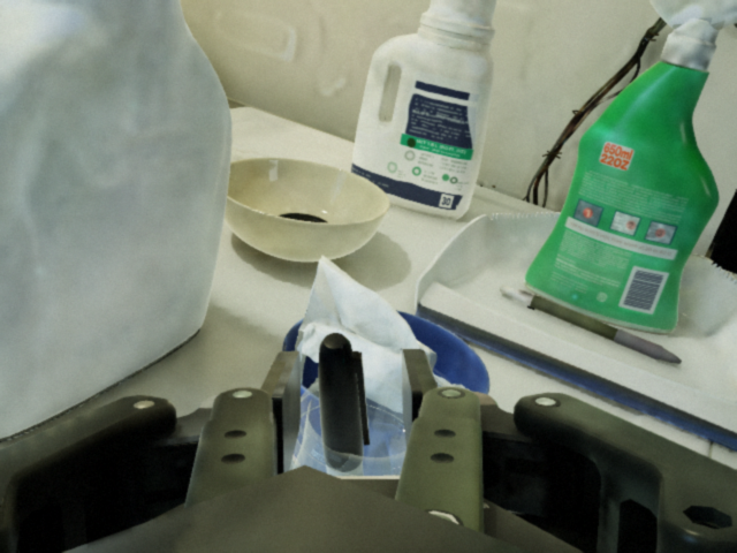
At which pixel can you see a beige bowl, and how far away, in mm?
[283,237], 481 mm

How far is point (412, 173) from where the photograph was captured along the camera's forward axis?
66.3 cm

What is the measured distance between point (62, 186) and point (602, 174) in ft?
1.25

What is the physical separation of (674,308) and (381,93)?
336 millimetres

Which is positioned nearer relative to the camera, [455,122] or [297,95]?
[455,122]

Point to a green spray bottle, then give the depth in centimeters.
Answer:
[637, 169], 48.2 centimeters

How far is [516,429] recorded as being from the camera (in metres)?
0.13

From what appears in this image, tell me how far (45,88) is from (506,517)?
231mm

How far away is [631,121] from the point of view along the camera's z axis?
0.48 meters

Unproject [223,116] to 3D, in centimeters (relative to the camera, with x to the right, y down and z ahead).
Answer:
(-7.4, -8.2, 33.9)

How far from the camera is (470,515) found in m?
0.08

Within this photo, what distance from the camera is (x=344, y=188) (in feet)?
1.94

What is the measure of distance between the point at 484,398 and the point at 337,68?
0.90 meters

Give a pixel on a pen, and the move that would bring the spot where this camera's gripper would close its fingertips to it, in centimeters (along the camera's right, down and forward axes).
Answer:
(556, 311), offset (15.1, -0.3, 33.0)

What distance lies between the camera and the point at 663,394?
1.413 ft

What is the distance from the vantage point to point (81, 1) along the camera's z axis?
0.25 meters

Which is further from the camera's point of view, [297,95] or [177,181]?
[297,95]

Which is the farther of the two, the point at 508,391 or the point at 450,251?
the point at 450,251

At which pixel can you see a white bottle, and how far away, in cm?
[412,89], 63.3 cm

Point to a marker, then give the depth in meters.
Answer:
(350, 423), 0.186 meters

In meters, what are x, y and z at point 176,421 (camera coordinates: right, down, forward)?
(-0.038, 0.029, 0.132)

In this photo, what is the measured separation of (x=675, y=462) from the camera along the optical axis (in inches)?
4.05
